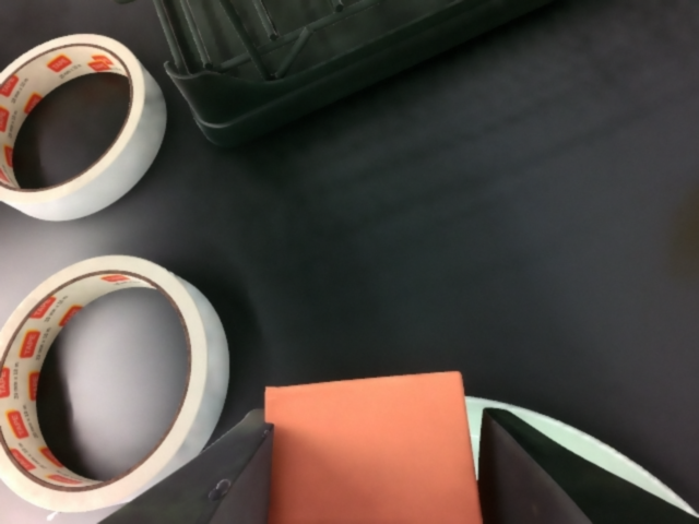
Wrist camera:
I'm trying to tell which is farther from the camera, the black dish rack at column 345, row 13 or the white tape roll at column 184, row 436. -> The black dish rack is the farther one.
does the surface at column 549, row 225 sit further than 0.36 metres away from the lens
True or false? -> false
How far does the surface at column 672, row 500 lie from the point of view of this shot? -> 13.2 centimetres from the camera.
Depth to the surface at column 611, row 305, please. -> Approximately 17.1 centimetres.
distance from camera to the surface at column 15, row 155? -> I'd say 24.4 centimetres.
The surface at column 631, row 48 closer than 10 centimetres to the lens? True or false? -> false
